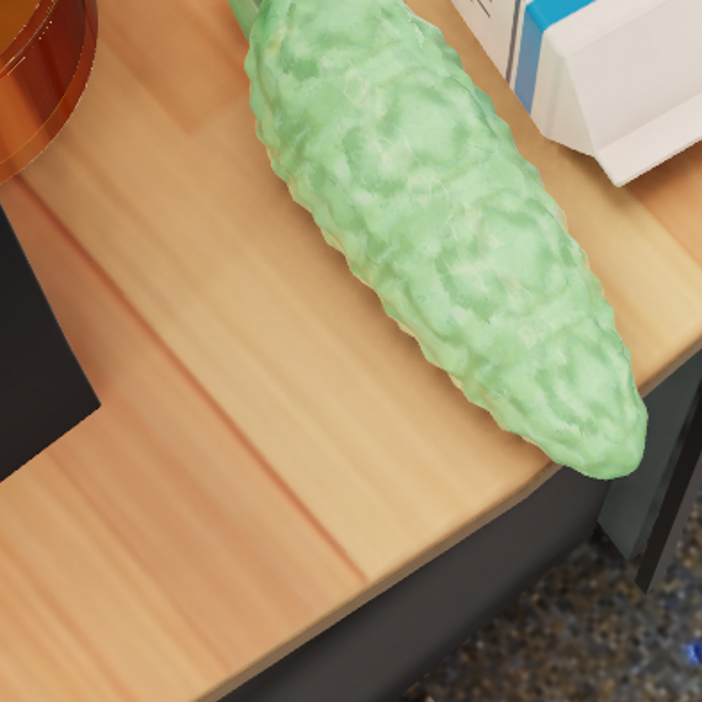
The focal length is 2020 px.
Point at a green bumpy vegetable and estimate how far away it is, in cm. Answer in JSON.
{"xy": [501, 296], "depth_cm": 34.6}
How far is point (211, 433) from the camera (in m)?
0.370
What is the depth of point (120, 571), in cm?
36.1
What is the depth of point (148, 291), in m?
0.377
